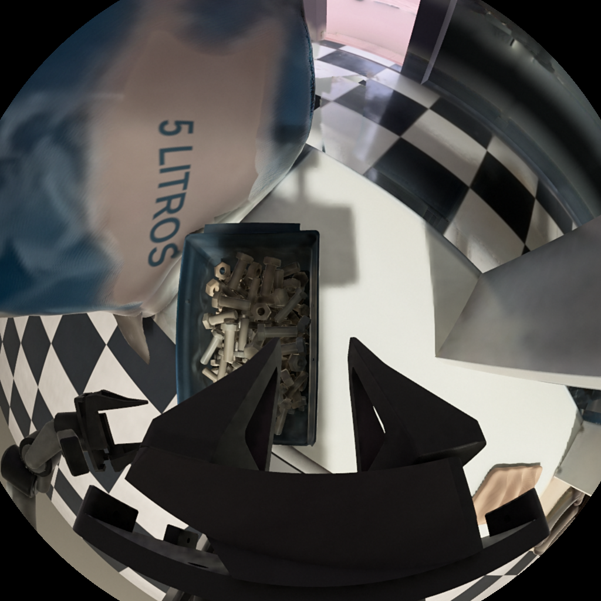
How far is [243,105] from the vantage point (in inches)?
5.33

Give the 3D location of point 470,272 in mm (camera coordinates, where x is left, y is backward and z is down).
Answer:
(-197, -231, -32)

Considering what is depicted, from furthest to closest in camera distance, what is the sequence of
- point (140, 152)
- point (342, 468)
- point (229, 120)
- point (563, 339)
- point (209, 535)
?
point (342, 468), point (229, 120), point (140, 152), point (563, 339), point (209, 535)

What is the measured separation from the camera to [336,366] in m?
0.225

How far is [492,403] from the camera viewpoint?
20.8cm

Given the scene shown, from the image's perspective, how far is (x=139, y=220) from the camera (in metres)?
0.132

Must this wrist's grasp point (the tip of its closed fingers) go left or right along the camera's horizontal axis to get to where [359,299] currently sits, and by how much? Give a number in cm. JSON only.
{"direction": "right", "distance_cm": 5.1}

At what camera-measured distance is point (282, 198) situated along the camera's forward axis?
25.1cm

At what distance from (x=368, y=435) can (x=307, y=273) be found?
0.172 m

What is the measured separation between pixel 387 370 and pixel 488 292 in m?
0.199

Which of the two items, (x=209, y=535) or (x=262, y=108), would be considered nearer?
(x=209, y=535)

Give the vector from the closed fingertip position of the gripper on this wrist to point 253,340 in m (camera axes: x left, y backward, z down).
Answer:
(0.042, -0.062, 0.008)

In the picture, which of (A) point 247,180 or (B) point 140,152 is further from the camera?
(A) point 247,180

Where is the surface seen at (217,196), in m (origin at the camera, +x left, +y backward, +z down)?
(0.068, -0.178, -0.086)

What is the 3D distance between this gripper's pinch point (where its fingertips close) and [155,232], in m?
0.135

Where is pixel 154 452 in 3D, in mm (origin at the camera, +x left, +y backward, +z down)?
(30, -37, 31)

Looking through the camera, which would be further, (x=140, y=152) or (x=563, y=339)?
(x=140, y=152)

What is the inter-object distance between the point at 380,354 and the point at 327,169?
0.214 metres

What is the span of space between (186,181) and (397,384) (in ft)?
0.576

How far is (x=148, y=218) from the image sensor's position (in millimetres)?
136

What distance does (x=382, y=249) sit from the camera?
23.8 cm

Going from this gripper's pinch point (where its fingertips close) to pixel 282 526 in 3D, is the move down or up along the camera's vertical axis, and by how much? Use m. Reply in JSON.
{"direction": "down", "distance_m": 0.016}

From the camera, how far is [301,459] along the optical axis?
0.602 m

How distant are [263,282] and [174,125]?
0.427 feet

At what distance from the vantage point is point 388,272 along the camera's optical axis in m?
0.235

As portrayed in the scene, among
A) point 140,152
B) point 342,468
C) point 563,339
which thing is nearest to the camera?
point 563,339

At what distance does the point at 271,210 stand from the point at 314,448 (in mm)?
256
